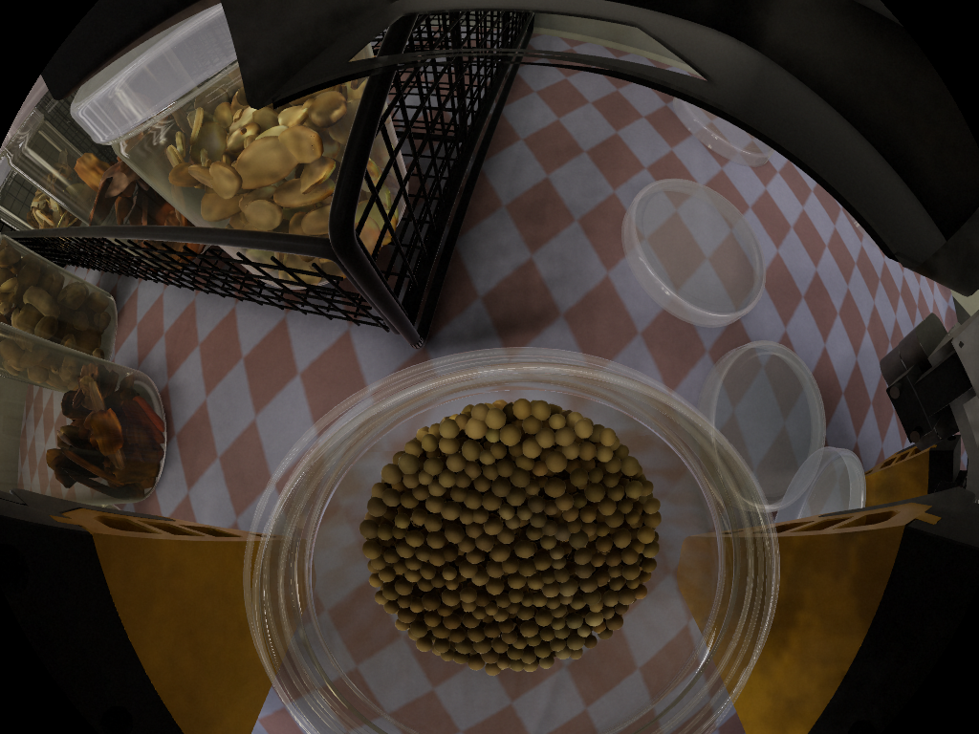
- Determine if the end effector, advanced 4 centimeters along its pointing direction, would still be short of the surface at (783, 319). Return a boolean.
- true
- Which side of the fingers is the surface at (218, 508) on, and how far over? Report lengths in centimeters. Tell me briefly.
- Estimate: 14.0 centimeters to the left.
- Give me the fingertip distance to the surface at (192, 453). Report lengths in centimeters. Tell me briefly.
- approx 17.7 centimeters
- Along the direction of approach, how far does the surface at (218, 508) lie ahead of the tips? Report lengths in centimeters. Tell me briefly.
- About 6.7 centimeters along the axis.
- on the wrist cam picture how far up or down is the surface at (783, 319) from where the fingers aim
Report lengths in centimeters. Tell me briefly.
- Offset is 7.7 centimeters up.
